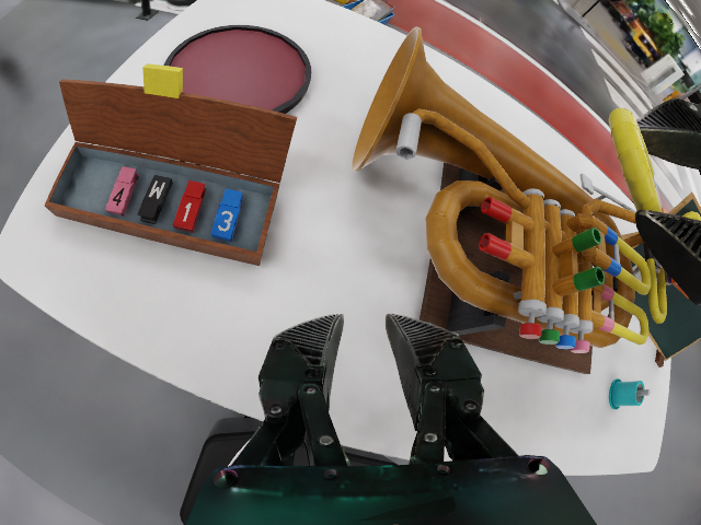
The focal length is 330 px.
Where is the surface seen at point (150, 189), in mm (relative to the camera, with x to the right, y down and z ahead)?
(-191, -69, 274)

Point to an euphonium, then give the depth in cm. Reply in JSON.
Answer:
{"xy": [413, 117], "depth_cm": 23.7}

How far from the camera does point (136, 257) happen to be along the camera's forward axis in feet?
0.887

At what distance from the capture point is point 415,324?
0.169 metres

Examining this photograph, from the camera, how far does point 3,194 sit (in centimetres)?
81.1

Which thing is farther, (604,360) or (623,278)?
(604,360)

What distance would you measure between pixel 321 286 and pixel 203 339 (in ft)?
0.401

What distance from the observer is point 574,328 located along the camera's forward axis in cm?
24.7

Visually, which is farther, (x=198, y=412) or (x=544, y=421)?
(x=198, y=412)

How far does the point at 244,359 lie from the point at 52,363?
3.444 feet

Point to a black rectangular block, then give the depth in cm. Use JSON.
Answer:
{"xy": [157, 186], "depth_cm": 27.7}

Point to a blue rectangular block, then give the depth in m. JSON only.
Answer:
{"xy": [230, 199], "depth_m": 0.293}

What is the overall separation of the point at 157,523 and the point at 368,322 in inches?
43.21

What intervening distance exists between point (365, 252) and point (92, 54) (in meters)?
1.836

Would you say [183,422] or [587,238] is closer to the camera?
[587,238]

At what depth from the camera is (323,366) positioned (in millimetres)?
124

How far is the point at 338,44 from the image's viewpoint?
1.399 feet

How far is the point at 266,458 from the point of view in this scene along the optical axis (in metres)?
0.086

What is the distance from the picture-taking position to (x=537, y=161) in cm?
30.9

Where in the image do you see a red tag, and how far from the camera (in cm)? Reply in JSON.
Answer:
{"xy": [188, 198], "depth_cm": 28.3}

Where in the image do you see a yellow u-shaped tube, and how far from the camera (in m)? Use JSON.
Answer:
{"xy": [633, 160], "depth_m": 0.087}

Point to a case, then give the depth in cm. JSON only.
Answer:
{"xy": [124, 116], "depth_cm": 23.1}

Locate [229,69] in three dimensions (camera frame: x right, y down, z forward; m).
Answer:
(-0.151, -0.241, 0.349)
